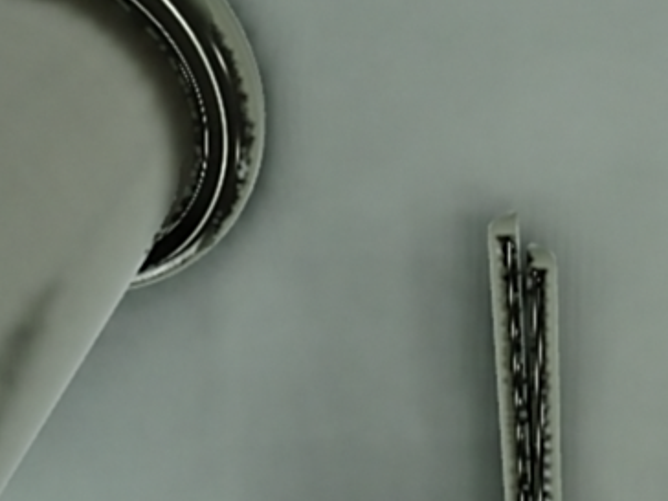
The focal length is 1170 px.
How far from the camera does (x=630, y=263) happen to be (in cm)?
8.1

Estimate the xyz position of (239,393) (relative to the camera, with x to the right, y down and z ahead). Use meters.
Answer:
(-0.007, 0.011, 0.092)

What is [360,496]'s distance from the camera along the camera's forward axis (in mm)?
95

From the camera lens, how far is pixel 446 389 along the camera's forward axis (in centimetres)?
8.9

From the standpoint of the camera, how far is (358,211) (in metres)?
0.083

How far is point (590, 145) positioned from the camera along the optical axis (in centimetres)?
7.8

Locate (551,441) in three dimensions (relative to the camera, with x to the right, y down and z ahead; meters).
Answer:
(0.016, 0.014, 0.085)

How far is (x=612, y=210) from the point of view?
0.079 m

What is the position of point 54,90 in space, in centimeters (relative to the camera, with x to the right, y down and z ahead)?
(-1.3, -0.8, 6.2)

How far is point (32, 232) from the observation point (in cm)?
5.5

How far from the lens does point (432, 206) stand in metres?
0.082

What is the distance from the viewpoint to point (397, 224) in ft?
0.271
